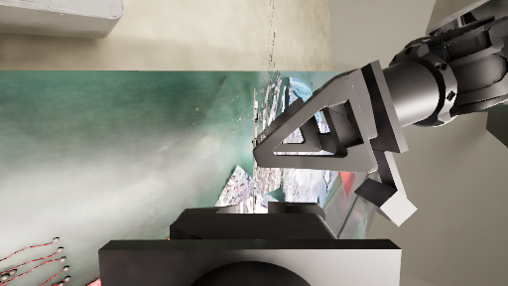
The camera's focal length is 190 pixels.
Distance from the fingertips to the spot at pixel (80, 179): 17 centimetres.
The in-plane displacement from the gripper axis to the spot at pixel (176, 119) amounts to 10 centimetres to the left and 9 centimetres up.
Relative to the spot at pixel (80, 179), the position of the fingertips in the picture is lower.
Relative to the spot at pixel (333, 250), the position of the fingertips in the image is higher.
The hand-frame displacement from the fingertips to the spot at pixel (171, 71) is 11 centimetres to the left, 15 centimetres up and 9 centimetres forward.
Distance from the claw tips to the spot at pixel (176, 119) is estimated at 16 centimetres.
